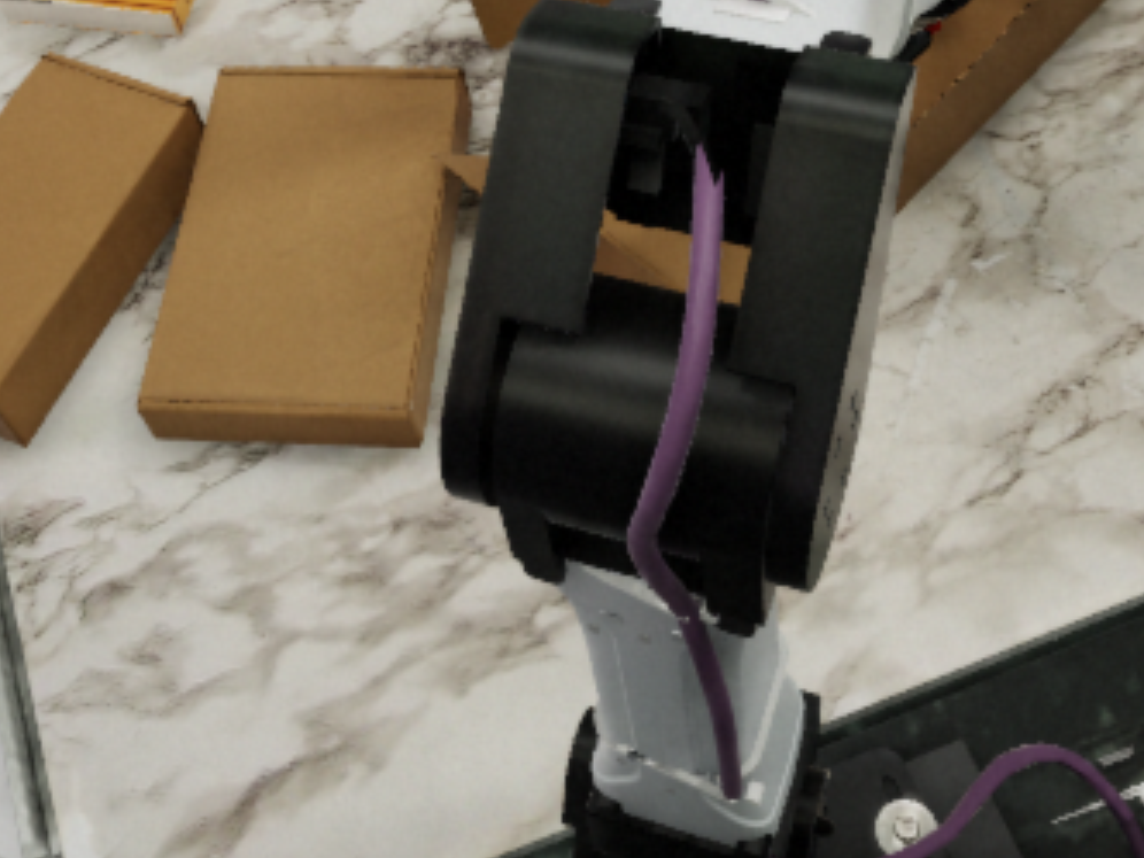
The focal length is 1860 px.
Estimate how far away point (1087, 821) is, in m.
0.75
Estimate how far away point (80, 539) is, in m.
0.88
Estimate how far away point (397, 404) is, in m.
0.86
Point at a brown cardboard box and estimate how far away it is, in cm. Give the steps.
Pixel: (294, 267)
Endpoints: (180, 234), (447, 273)
Span in the image = √((447 - 180)² + (273 - 234)²) = 270 px
Physical span ≈ 13.6 cm
Depth = focal length · physical span / span in the image = 1860 · 13.6 / 270 = 93.7 cm
